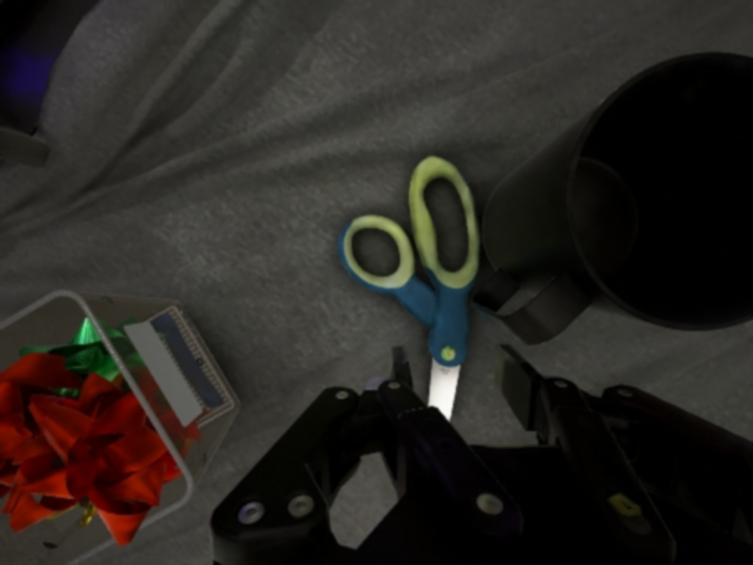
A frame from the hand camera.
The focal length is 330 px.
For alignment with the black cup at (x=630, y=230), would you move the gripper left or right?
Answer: right
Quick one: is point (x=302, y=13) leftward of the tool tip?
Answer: yes
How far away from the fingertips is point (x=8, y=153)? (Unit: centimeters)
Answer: 26cm
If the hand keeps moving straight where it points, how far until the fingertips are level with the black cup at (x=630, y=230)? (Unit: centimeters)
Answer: 2cm
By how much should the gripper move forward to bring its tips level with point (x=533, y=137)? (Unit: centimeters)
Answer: 6cm
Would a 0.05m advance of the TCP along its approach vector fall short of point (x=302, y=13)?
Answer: yes
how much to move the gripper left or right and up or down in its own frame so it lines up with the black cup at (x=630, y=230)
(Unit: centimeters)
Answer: right by 9cm / up by 6cm
